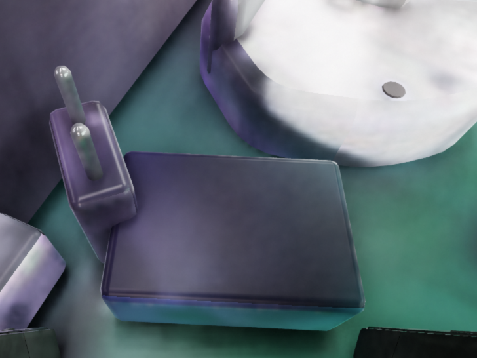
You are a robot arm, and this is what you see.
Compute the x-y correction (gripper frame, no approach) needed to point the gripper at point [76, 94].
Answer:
32 millimetres left, then 57 millimetres up
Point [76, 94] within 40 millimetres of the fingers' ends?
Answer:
no
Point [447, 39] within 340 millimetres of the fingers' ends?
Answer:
yes
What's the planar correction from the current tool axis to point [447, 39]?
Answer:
93 millimetres right, then 69 millimetres up
